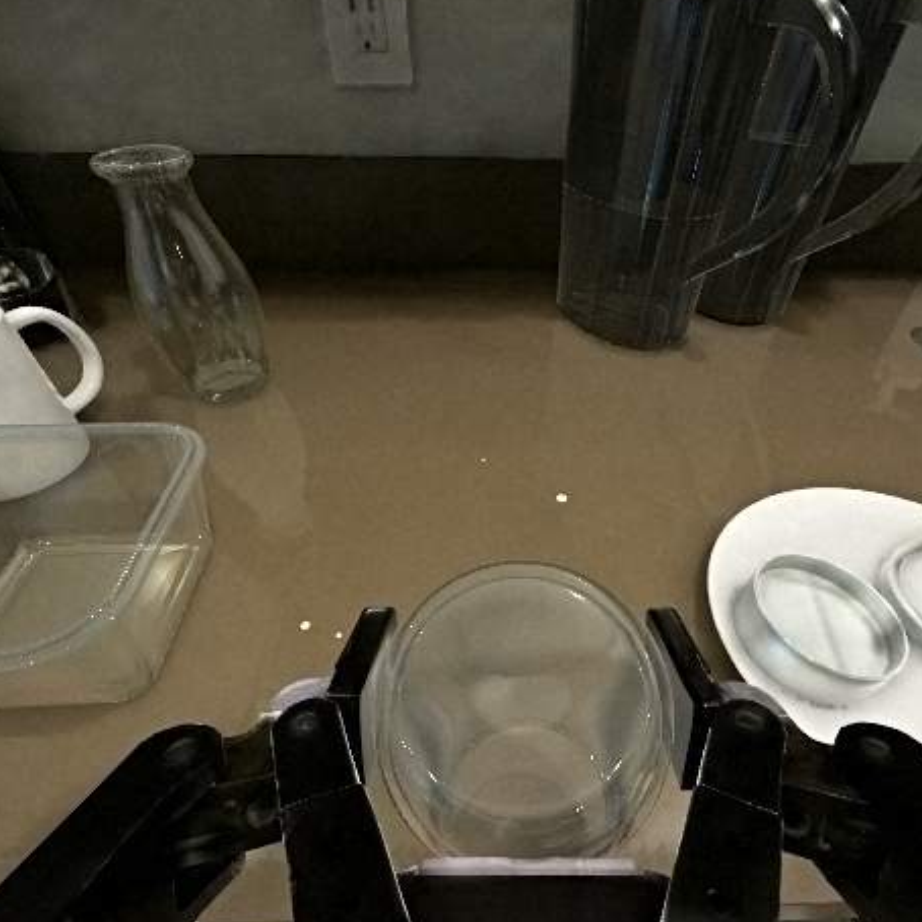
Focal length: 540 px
In this wrist-cam shot, should you move up or down to point straight at the water pitcher located at (663, 63)?
(A) up (B) down
(A)
Determine if the clear food container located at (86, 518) is positioned left of the end effector.
(A) Yes (B) No
(A)
What's the approach distance from the fingertips to the water pitcher located at (663, 63)?
(A) 557 millimetres (B) 317 millimetres
(B)
Tell me the sideways distance I'd have to cover to line up with the water pitcher located at (663, 63).
(A) left by 99 millimetres (B) right by 99 millimetres
(B)
Tell me how much farther the gripper must advance to line up with the clear food container.
(A) 168 millimetres (B) 91 millimetres
(A)
